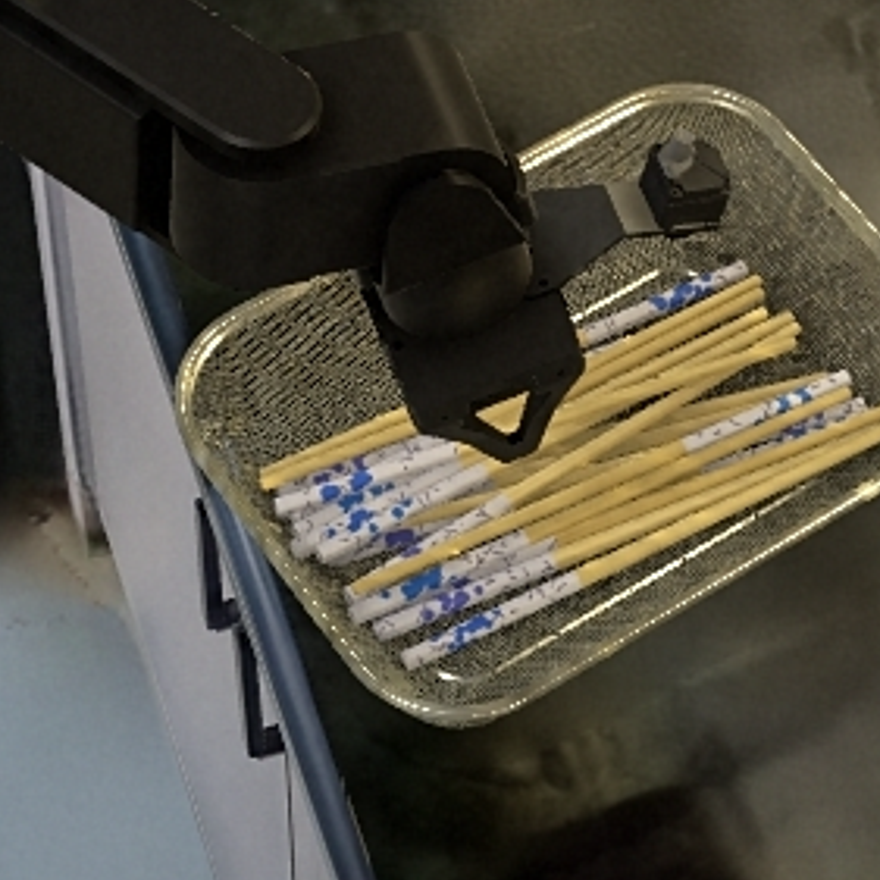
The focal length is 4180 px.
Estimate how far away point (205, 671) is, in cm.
220.2
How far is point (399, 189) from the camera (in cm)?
143.5
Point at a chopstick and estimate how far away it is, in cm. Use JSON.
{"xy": [640, 468], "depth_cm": 169.0}
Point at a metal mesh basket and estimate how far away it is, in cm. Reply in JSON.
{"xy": [355, 649], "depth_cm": 159.4}
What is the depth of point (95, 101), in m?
1.433
